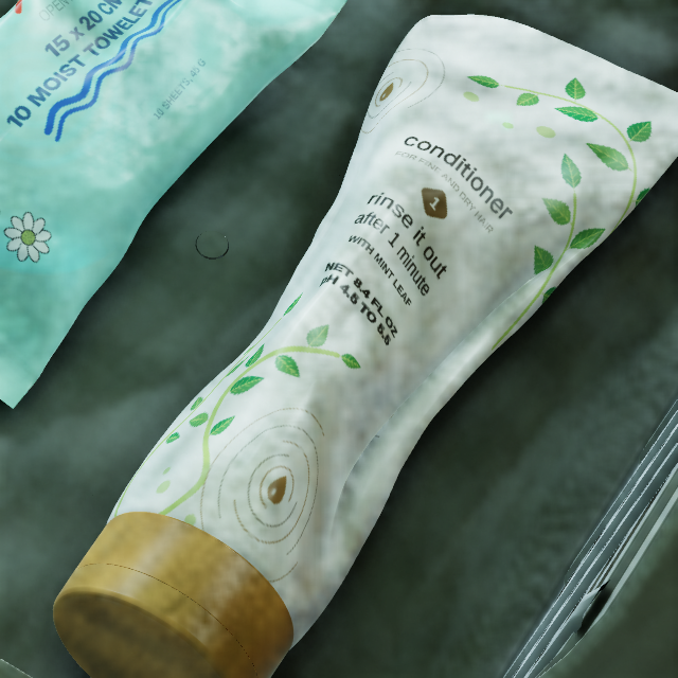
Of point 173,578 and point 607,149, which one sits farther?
point 607,149

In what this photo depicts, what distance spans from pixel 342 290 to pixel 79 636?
9.5 cm

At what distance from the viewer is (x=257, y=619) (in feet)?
1.852

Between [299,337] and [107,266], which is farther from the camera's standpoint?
[107,266]

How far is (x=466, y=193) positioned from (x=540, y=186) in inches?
0.81

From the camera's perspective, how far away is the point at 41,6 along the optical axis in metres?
0.629

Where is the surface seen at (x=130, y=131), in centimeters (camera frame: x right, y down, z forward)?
(-4.8, -4.7, 62.8)

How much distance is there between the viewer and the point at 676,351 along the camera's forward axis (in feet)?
2.139

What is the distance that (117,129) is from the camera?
0.626 meters

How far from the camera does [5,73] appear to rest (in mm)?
623

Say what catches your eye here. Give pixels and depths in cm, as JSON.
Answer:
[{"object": "white tube bottle", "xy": [512, 148], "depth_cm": 64.2}]

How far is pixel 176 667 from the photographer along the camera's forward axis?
1.856 feet

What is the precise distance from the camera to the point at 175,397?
0.633 m

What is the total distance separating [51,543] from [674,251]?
170 mm

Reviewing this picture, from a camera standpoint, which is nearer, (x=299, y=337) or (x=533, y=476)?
(x=299, y=337)

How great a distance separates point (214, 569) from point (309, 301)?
2.72 inches

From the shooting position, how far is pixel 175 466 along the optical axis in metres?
0.578

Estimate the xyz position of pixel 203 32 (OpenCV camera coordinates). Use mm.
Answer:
(-32, -72, 640)
